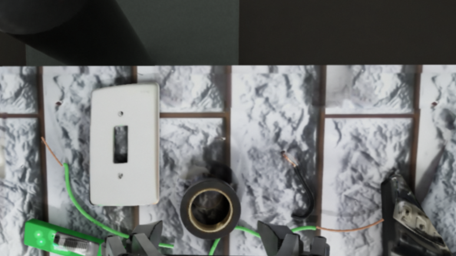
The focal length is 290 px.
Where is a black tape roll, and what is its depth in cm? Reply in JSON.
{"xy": [202, 228], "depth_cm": 27.6}
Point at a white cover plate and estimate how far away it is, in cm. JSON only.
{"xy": [107, 111], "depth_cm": 27.9}
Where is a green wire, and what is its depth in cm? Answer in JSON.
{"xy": [69, 190], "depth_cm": 28.5}
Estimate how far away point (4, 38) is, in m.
1.012
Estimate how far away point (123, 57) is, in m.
0.484
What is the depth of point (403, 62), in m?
1.006
